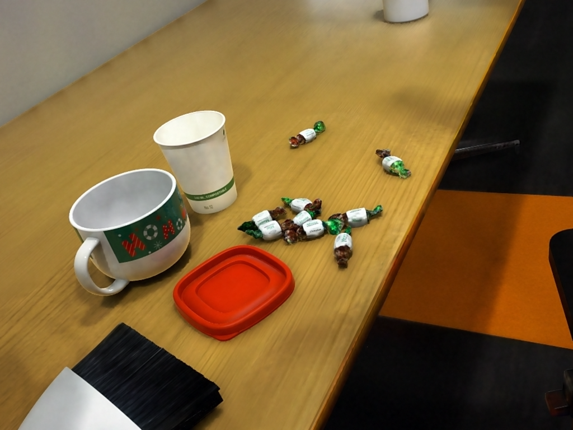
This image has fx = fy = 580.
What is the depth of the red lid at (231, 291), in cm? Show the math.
True size ≈ 11.4 cm
Edges: (188, 322), (279, 258)
Size in pixels = √((279 - 188)² + (322 - 258)²) = 111 px
Distance from the camera = focal length × true size / size in pixels = 580 × 11.4 / 111 = 59.6 cm
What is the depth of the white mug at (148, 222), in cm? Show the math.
True size ≈ 11.8 cm
Edges: (80, 246), (186, 210)
Size in pixels = √((186 - 80)² + (246 - 210)²) = 112 px
Distance from the camera = focal length × true size / size in pixels = 580 × 11.8 / 112 = 61.1 cm
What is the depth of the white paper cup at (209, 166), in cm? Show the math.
True size ≈ 12.9 cm
Edges: (181, 115), (231, 204)
Size in pixels = √((231 - 181)² + (204 - 115)²) = 102 px
Distance from the camera = focal length × true size / size in pixels = 580 × 12.9 / 102 = 73.4 cm
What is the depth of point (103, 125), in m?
1.067
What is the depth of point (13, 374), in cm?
56.9
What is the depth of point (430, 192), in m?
0.680
